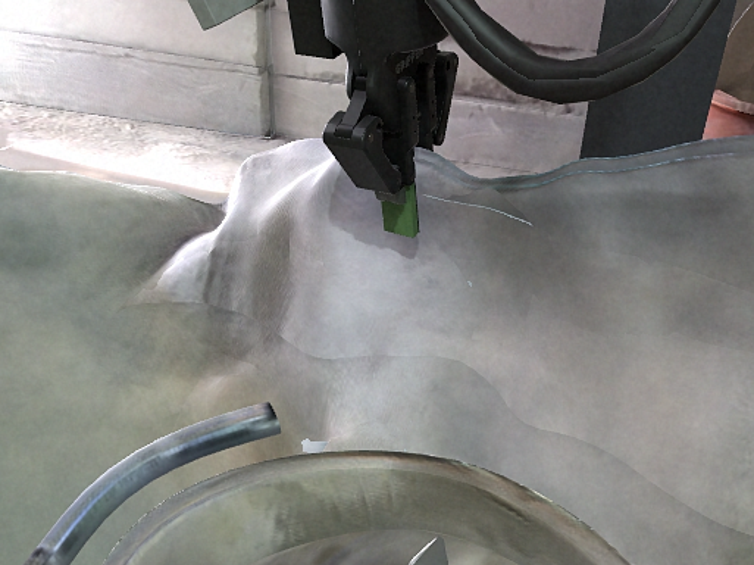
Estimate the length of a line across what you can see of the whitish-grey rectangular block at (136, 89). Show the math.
Actual span: about 12.0 cm
Opposite edges: (133, 120), (142, 48)
Span in pixels = sqrt((142 - 133)^2 + (120 - 48)^2) = 73 px
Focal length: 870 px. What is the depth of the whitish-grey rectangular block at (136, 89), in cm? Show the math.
Depth = focal length * actual span / span in pixels = 870 * 12.0 / 73 = 143.0 cm
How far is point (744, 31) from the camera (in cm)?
118.0
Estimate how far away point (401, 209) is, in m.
0.557
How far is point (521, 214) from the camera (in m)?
0.534
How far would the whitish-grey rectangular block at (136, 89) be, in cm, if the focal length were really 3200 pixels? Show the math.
Depth = focal length * actual span / span in pixels = 3200 * 12.0 / 73 = 526.0 cm
